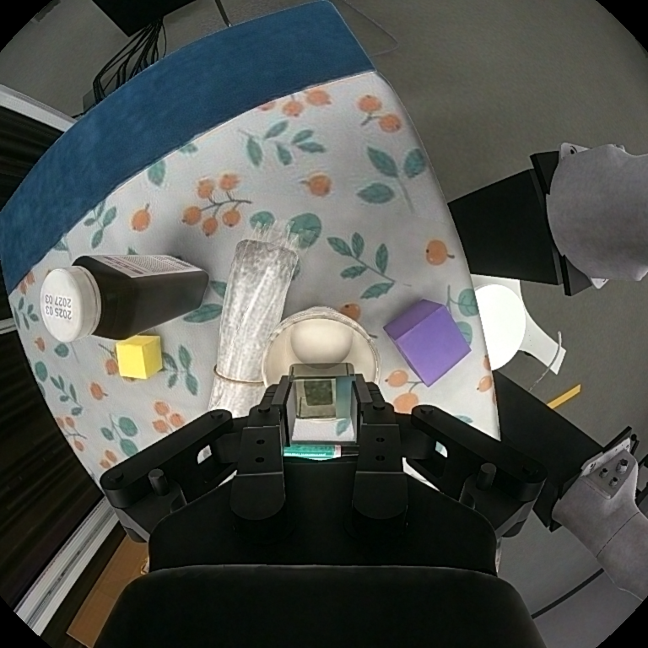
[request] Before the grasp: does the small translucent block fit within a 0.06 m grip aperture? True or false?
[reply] true
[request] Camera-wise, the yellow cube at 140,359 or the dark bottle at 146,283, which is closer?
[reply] dark bottle
